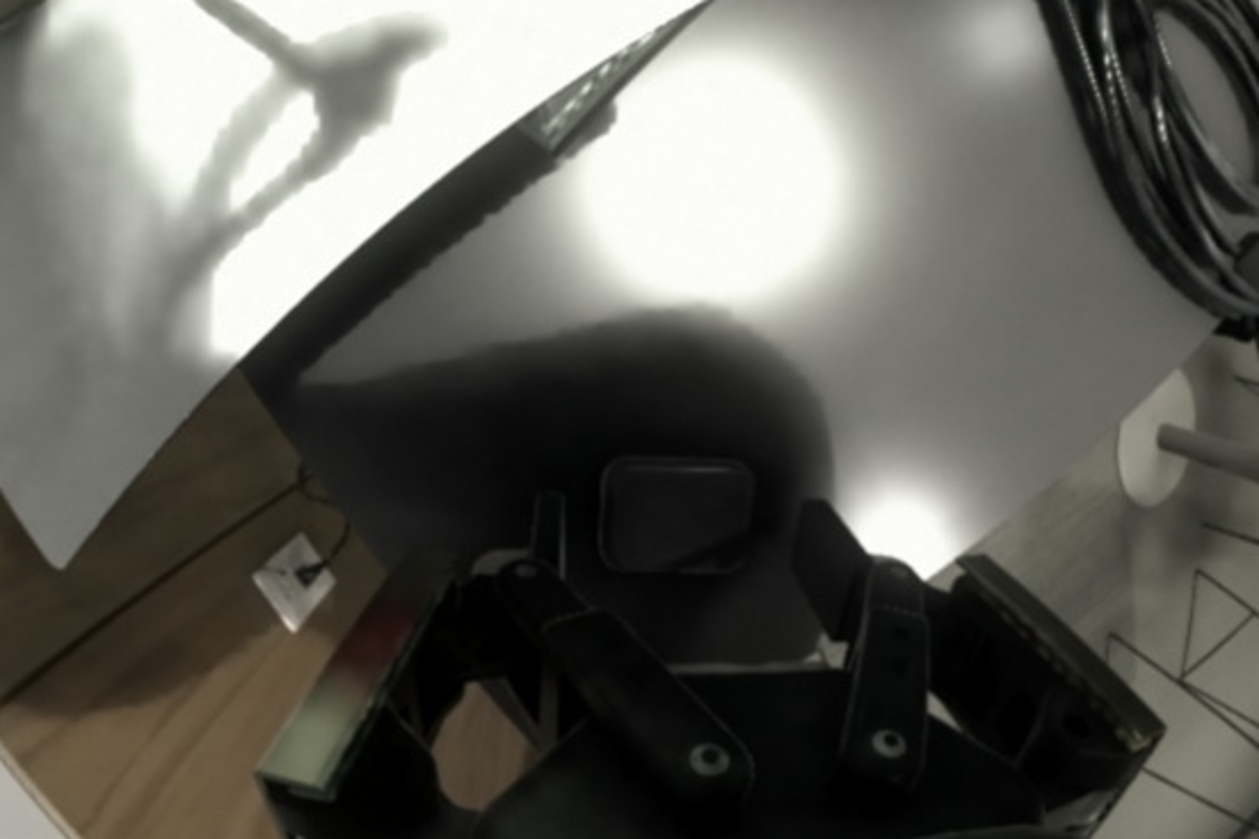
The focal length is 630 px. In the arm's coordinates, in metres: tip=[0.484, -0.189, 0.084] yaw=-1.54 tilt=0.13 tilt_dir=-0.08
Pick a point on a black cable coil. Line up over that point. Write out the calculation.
Black cable coil: at (1107, 83)
Spot straight below the gripper: (678, 509)
Error right in the image ~ 0.141 m
Error up in the image ~ 0.149 m
Image right, in the arm's axes = (cos(yaw), sin(yaw)) = (cos(-1.54), sin(-1.54)) = (0.031, -1.000)
Image up, in the arm's axes = (-sin(yaw), cos(yaw)) = (1.000, 0.031)
Move = error right * image right + error up * image up = 0.141 * (0.031, -1.000) + 0.149 * (1.000, 0.031) = (0.153, -0.136) m
Goal = tip + move = (0.484, -0.189) + (0.153, -0.136) = (0.637, -0.325) m
Length of the move = sqrt(0.153**2 + (-0.136)**2) = 0.205 m
Lined up before the move (within 0.02 m)? 0.205 >= 0.02, so no
